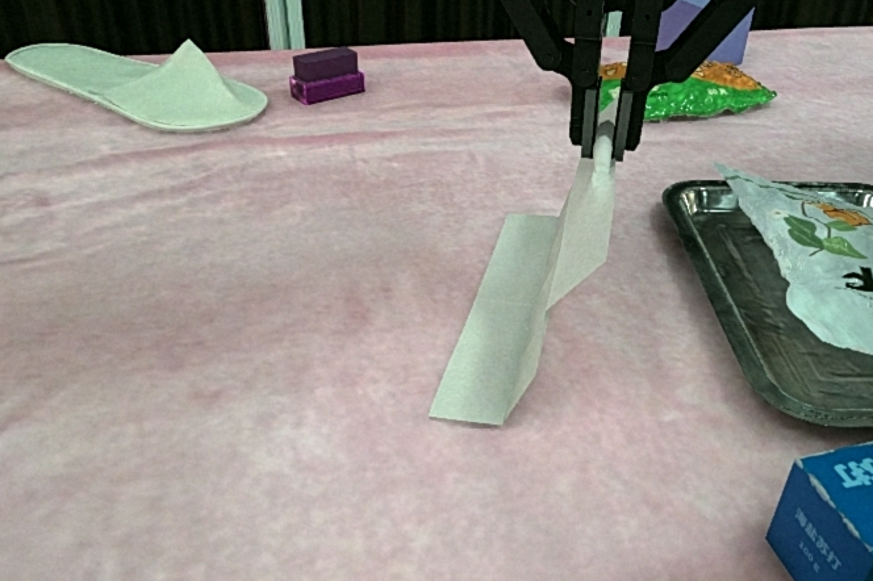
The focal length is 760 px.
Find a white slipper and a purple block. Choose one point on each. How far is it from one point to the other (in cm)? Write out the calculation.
White slipper: at (103, 82), depth ≈ 71.5 cm
Purple block: at (314, 76), depth ≈ 70.0 cm
Difference across the image ≈ 20.4 cm
Depth difference = 71.5 − 70.0 = 1.5 cm
Distance = √(difference across the image² + depth difference²) = √(20.4² + 1.5²) = 20.5 cm
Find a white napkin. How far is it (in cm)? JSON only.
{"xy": [506, 368], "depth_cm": 40.2}
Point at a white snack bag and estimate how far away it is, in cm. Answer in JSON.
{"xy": [865, 293], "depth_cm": 42.2}
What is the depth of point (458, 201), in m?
0.56
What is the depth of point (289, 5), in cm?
107.4
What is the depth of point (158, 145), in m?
0.62
